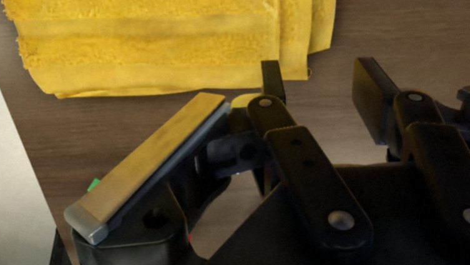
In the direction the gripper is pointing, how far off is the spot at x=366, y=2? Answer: About 6.3 centimetres, forward only.
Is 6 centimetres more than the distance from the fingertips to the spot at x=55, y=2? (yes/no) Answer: No.
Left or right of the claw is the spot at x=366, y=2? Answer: The spot at x=366, y=2? right.
